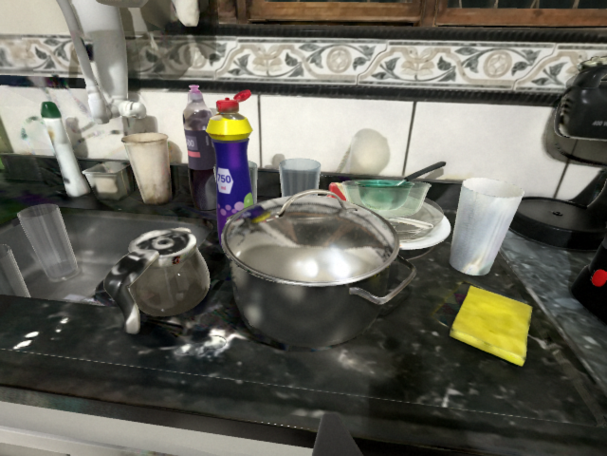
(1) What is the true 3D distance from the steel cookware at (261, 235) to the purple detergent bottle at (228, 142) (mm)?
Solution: Close to 215 mm.
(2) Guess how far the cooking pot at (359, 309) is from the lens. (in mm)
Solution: About 381 mm from the camera.
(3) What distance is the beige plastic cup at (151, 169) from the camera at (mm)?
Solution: The depth is 737 mm.
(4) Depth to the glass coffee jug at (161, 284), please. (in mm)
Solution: I'd say 423 mm.
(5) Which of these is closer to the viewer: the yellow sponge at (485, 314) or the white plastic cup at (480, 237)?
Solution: It looks like the yellow sponge is nearer.
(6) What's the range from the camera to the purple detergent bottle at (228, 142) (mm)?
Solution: Estimated at 523 mm.
